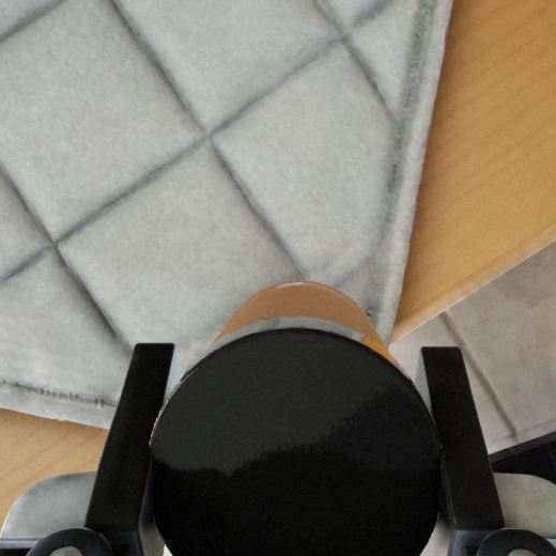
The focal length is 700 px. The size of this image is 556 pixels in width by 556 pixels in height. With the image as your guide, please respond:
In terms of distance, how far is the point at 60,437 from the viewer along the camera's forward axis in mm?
227

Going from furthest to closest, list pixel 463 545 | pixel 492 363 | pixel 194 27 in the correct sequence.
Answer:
1. pixel 492 363
2. pixel 194 27
3. pixel 463 545

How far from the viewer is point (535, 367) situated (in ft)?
3.649

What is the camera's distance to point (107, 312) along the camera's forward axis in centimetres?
21.1

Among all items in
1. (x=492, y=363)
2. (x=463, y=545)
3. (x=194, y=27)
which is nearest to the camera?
(x=463, y=545)

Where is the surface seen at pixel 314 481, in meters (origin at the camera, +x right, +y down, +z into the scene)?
(0.006, 0.030, 0.106)

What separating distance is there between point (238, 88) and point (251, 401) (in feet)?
0.411

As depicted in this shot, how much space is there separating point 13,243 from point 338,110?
0.340 ft

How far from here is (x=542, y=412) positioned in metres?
1.119

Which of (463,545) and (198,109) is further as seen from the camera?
(198,109)

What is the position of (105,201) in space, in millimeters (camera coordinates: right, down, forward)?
(-51, -23, 209)

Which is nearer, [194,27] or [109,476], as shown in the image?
[109,476]

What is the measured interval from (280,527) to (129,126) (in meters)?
0.136

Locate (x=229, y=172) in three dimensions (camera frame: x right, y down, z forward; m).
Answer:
(-0.015, -0.032, 0.210)

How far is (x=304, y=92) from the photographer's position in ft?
0.671

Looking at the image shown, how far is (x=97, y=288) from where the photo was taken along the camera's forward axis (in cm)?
20.9

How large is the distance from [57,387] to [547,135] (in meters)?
0.171

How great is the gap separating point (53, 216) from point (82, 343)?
3.9cm

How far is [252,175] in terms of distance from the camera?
0.680ft

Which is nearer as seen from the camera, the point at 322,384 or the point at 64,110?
the point at 322,384

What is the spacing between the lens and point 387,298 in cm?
21.3

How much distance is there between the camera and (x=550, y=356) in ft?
3.645
